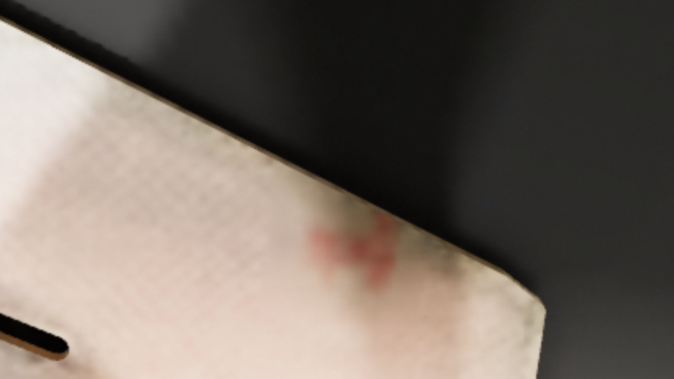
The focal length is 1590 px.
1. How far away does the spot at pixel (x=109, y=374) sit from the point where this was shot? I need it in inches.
4.5 inches.
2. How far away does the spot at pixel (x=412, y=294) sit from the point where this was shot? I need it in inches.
4.5 inches.
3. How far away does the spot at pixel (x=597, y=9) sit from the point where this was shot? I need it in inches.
4.4 inches.
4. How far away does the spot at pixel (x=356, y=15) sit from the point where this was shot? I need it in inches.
4.3 inches.
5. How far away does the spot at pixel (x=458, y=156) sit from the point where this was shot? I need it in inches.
4.5 inches.
